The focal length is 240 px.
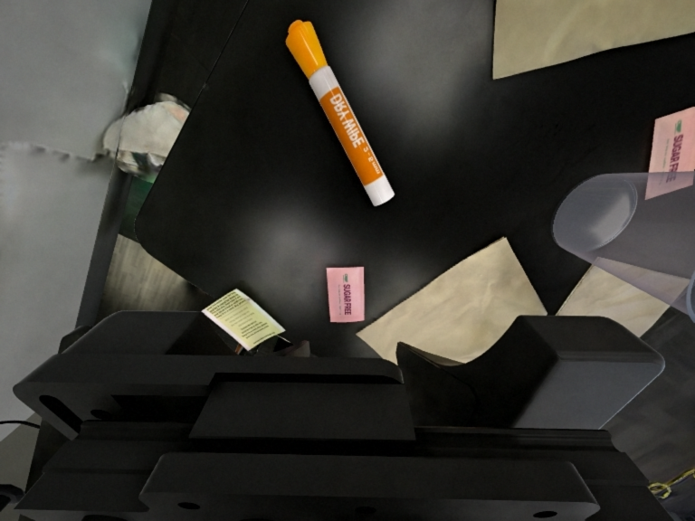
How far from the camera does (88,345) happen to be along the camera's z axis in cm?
4.2

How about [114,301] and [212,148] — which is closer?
[212,148]

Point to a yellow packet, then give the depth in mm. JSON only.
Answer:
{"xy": [233, 304], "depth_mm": 228}

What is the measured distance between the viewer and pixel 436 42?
157 millimetres

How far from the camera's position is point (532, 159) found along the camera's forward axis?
187mm

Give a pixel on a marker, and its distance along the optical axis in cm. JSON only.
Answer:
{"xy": [342, 114], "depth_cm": 15.7}

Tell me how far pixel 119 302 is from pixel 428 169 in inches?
71.67

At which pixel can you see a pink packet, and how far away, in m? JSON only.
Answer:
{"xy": [341, 285], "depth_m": 0.224}

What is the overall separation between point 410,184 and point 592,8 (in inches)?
5.83

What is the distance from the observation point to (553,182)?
19.4 centimetres

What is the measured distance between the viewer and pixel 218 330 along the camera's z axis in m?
1.460

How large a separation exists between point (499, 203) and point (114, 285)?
5.914 feet

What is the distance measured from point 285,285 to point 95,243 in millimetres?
1394

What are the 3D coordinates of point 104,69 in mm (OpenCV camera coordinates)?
(-763, -601, 750)

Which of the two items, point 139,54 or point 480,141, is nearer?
point 480,141

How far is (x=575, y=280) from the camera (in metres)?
0.232

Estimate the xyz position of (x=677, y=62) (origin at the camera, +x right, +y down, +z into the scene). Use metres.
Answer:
(0.227, -0.136, 0.164)

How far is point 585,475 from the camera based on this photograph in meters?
0.031

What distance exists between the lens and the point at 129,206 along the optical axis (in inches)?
45.06

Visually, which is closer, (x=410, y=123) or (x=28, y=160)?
(x=410, y=123)
